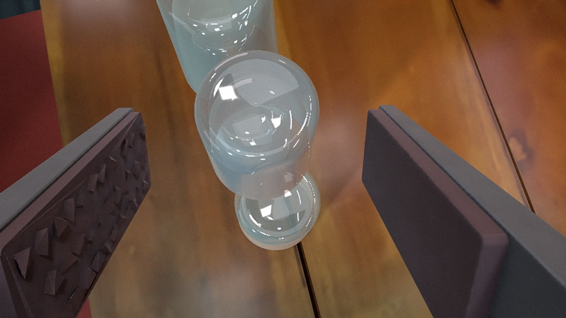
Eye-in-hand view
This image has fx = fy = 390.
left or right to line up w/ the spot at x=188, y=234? left
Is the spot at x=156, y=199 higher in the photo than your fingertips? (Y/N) N
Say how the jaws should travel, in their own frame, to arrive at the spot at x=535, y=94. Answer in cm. right by 19.2, down by 3.2, forward by 17.3
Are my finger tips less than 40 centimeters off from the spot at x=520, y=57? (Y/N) Y
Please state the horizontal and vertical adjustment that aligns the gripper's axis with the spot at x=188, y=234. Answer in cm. left by 4.8, down by 10.7
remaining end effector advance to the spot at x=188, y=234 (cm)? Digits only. 12.2
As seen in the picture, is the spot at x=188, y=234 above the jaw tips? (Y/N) N
